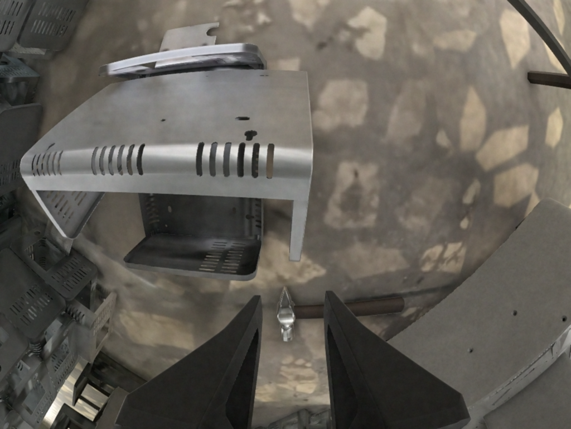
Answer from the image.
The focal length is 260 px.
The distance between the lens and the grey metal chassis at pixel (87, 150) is 14.4 centimetres.
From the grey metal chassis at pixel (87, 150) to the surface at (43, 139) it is 9.4 centimetres.
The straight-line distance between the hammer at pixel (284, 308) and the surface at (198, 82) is 34.9 centimetres.
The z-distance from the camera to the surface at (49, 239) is 38.5 centimetres.
